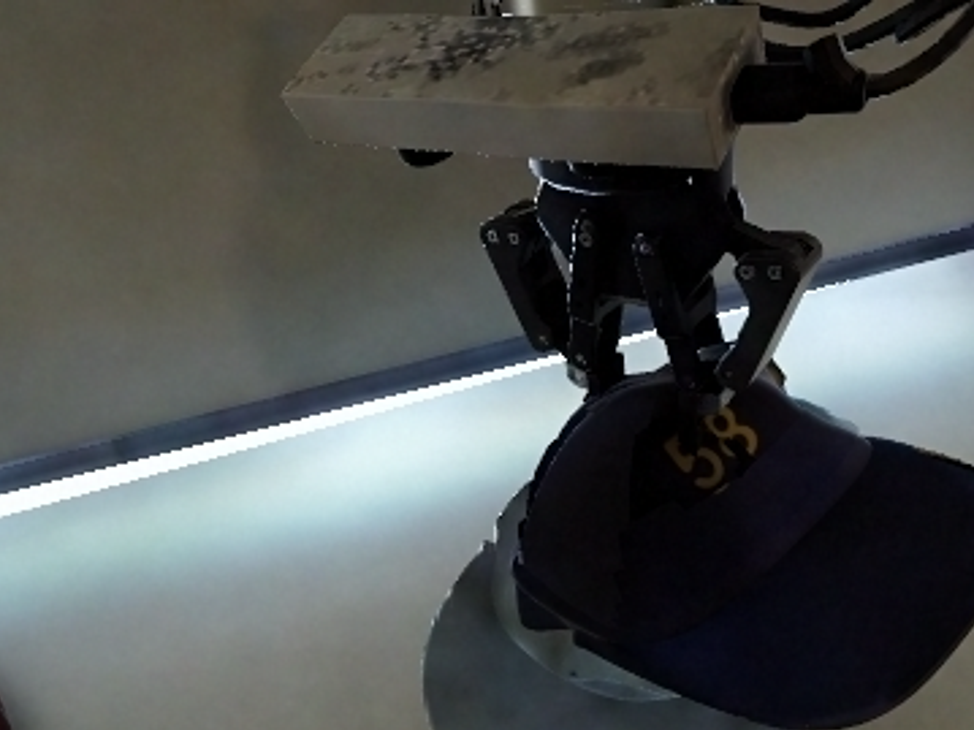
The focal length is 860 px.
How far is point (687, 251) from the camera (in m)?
0.32
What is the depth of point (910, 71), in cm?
20.0
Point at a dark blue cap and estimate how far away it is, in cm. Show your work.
Pixel: (774, 568)
Endpoints: (545, 448), (967, 633)
Size in pixels = √((967 − 545)² + (633 − 448)²) = 461 px
True size ≈ 17.6 cm
Depth = focal length × true size ÷ size in pixels = 860 × 17.6 ÷ 461 = 32.8 cm
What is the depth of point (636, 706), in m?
0.37
